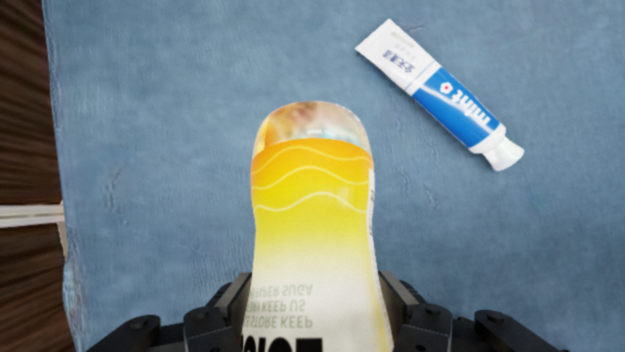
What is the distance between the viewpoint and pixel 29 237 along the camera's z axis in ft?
2.084

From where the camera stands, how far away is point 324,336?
0.316 feet

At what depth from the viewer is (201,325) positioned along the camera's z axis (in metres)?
0.092

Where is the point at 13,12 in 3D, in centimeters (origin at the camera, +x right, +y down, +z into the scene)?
(-49.3, -27.0, 46.9)

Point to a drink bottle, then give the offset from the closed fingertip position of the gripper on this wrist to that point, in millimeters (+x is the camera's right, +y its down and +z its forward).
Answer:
(339, 307), offset (8, -10, -41)

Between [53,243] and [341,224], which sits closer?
[341,224]

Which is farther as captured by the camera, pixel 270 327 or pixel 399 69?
pixel 399 69

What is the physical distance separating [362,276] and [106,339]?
87mm

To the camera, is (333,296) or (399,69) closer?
(333,296)

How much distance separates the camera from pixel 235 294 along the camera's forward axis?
4.55 inches

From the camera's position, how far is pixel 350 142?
0.132m

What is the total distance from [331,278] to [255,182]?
57 mm

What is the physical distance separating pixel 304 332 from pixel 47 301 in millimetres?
831

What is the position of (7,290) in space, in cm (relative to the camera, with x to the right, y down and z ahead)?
(-60.2, 22.6, 56.1)

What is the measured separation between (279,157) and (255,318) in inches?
2.57

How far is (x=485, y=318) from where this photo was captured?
3.68 inches

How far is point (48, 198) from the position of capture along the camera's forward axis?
2.231 feet

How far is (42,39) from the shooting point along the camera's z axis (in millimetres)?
529
